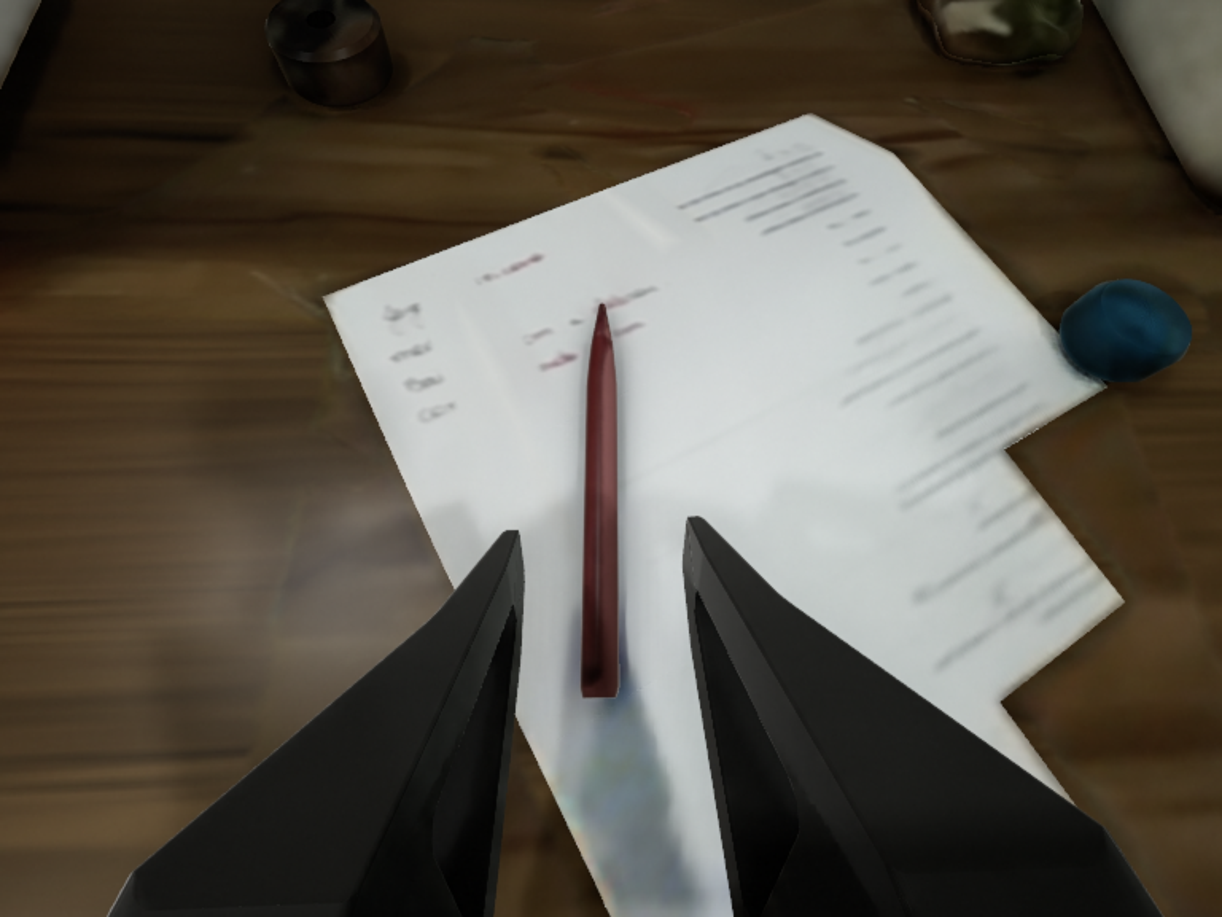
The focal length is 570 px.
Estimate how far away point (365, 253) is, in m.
0.191
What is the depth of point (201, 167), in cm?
20.1
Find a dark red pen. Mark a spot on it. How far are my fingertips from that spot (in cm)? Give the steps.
Where the fingertips would meet: at (602, 547), depth ≈ 11.8 cm
Dark red pen: at (597, 607), depth ≈ 14.2 cm
Ahead = object depth - fingertip depth = 14.2 - 11.8 = 2.4 cm
Right of the fingertips ≈ -0.2 cm
Down from the fingertips ≈ 1.9 cm
Straight-line distance = sqrt(ahead^2 + right^2 + down^2) = sqrt(2.4^2 + (-0.2)^2 + 1.9^2) = 3.1 cm
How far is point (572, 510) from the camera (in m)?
0.160
